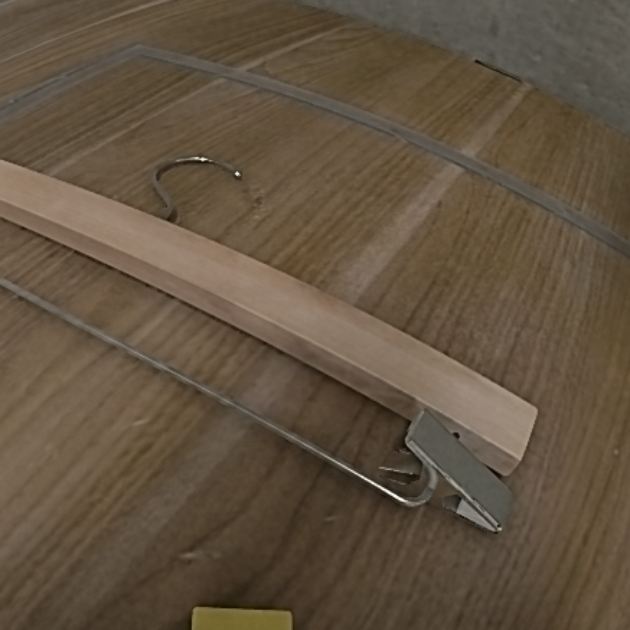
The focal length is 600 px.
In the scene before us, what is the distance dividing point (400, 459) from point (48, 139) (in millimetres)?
272

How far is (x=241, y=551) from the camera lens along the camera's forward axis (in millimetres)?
173

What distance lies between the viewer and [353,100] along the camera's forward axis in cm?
41.3

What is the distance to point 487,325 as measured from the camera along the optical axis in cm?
26.7

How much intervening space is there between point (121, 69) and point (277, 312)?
286 mm

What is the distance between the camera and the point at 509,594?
178 millimetres

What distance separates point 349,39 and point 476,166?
217 millimetres

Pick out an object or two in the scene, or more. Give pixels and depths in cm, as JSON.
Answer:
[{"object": "wooden bar", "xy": [327, 338], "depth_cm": 22.0}]

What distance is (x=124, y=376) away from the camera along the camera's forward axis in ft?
0.69

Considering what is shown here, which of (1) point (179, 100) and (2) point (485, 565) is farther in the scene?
(1) point (179, 100)

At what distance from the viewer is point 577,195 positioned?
0.38 meters

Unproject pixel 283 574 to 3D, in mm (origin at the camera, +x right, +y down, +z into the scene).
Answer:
(-8, 78, 170)

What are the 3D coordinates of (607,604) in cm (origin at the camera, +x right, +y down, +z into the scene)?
(11.0, 9.4, 18.2)

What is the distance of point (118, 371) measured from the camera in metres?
0.21

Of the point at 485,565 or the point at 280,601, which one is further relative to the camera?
the point at 485,565

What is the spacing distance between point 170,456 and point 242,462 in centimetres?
2.4

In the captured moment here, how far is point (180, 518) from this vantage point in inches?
6.95
